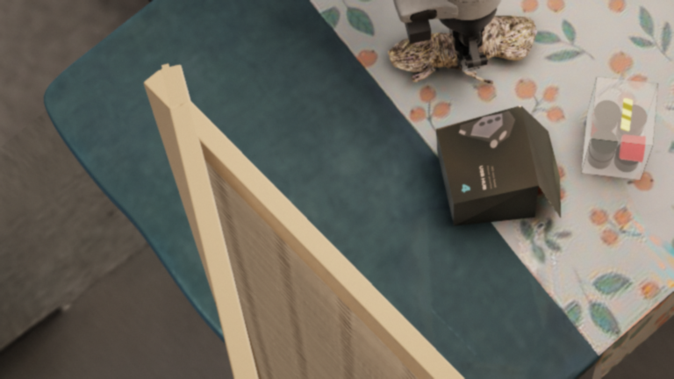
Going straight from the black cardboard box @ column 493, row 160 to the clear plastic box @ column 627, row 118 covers 0.16 m.
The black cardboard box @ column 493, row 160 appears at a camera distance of 2.06 m.
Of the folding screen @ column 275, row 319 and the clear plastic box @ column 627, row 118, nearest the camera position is the folding screen.
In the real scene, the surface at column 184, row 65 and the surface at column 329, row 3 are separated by 0.20 m, point to point.
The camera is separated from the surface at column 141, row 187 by 2.17 m.
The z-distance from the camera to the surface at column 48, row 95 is 2.22 m.
